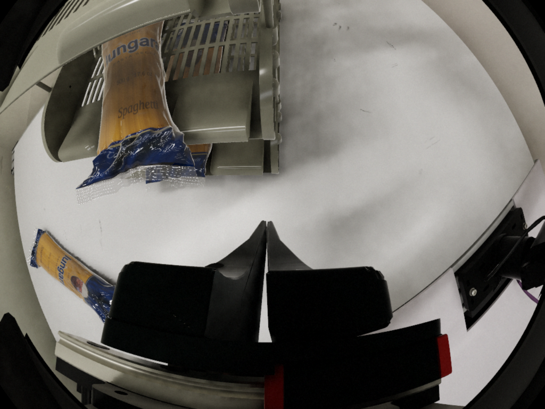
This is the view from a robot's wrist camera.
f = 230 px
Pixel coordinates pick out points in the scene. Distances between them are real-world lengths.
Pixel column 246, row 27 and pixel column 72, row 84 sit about 273 mm from each other.
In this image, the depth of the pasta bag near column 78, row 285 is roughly 234 mm.
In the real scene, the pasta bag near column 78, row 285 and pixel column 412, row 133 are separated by 532 mm, point to point.
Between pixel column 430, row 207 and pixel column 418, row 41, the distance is 307 mm.
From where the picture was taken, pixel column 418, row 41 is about 272 mm away.
